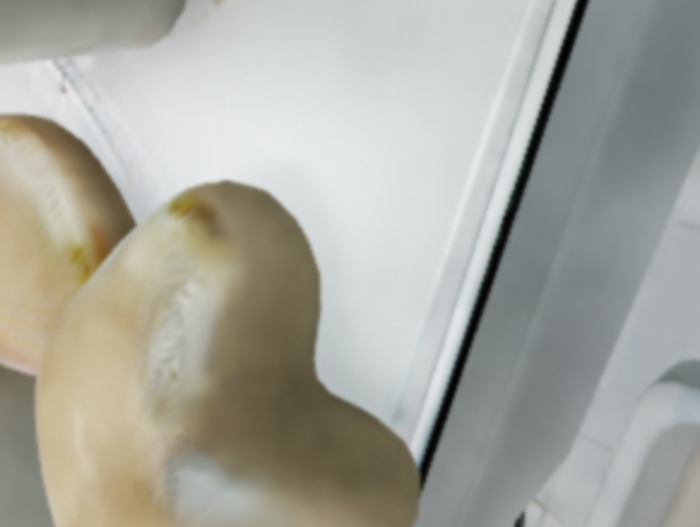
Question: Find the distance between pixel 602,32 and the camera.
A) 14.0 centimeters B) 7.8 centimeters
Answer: A)

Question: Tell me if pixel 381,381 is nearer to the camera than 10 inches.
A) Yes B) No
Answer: A)

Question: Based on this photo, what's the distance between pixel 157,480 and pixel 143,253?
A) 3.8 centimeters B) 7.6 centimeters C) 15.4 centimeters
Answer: A)

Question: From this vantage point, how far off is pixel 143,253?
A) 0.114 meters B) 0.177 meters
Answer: A)

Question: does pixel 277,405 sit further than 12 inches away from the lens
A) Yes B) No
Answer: B)

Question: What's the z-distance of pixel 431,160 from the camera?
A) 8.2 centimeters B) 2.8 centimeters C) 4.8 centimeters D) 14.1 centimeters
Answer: D)

